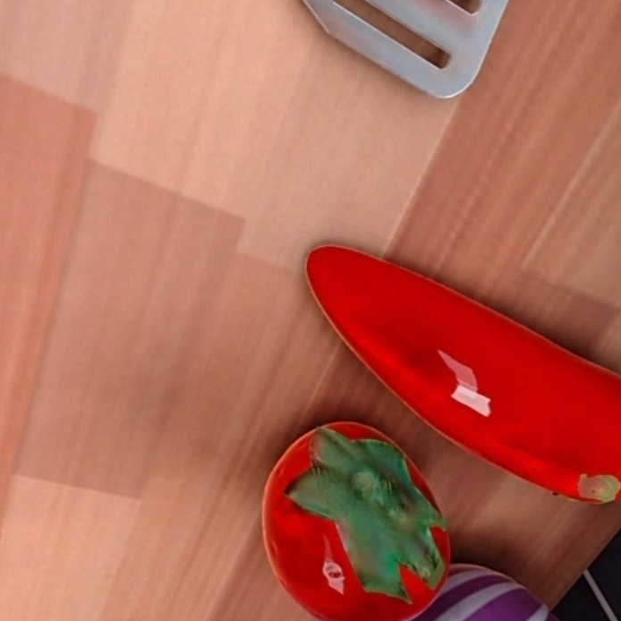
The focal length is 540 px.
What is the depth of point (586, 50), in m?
0.101
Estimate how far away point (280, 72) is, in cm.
9.5
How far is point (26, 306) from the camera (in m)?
0.107
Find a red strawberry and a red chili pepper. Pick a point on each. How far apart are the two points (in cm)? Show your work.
Red strawberry: at (345, 487), depth ≈ 10.4 cm
Red chili pepper: at (547, 395), depth ≈ 10.5 cm
Gap across the image ≈ 4.3 cm
Depth gap = 10.5 − 10.4 = 0.1 cm
Distance = √(gap across the image² + depth gap²) = √(4.3² + 0.1²) = 4.3 cm
